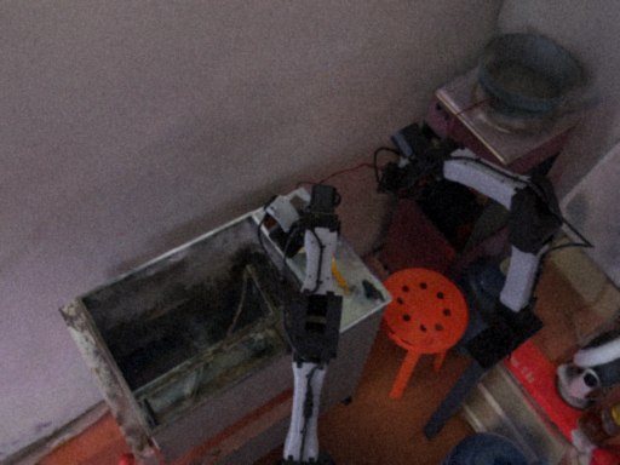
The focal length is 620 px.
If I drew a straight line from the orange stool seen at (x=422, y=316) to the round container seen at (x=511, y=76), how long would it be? 0.75m
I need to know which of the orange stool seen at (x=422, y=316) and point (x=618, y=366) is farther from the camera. The orange stool seen at (x=422, y=316)
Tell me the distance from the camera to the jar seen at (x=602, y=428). 1.65m
